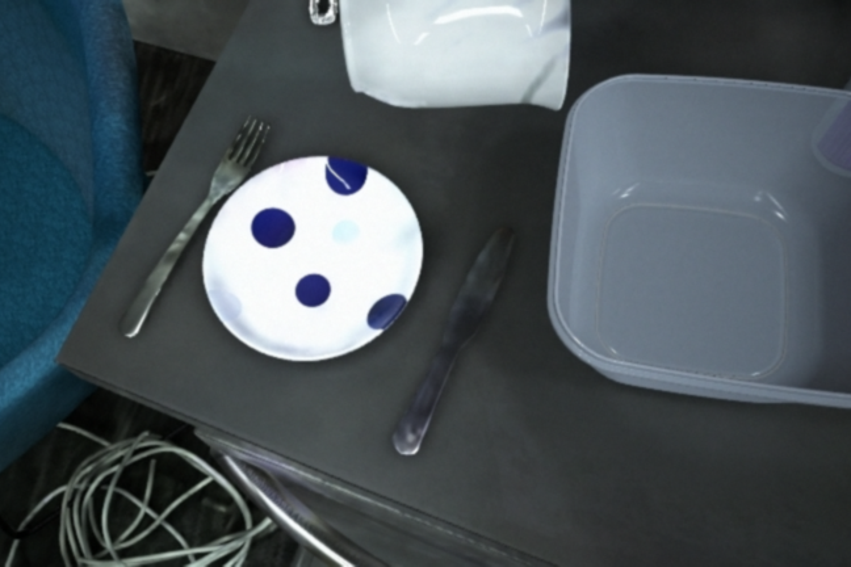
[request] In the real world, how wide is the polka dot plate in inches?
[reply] 5.4 inches.
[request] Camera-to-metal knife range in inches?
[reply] 19.9 inches.
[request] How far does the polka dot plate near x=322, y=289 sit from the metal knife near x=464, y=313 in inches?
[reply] 3.5 inches.
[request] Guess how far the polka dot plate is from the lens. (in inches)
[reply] 20.5 inches.
